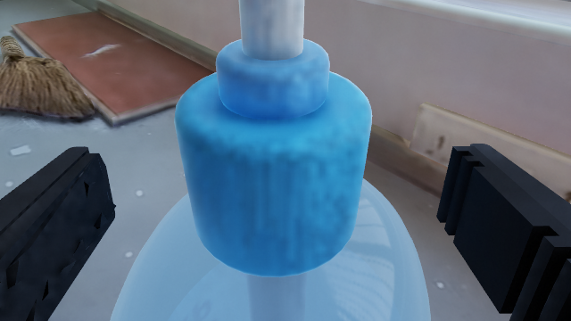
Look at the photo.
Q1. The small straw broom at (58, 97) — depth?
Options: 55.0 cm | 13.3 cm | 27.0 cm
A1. 55.0 cm

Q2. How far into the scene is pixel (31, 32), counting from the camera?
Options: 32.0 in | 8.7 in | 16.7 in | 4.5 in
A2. 32.0 in

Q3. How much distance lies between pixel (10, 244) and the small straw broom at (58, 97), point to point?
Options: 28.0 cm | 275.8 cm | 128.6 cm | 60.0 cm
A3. 60.0 cm

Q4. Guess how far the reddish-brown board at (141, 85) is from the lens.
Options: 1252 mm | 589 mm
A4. 589 mm

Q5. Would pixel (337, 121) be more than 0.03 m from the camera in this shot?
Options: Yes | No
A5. Yes

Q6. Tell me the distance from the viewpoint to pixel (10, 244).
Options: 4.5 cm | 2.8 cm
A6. 4.5 cm

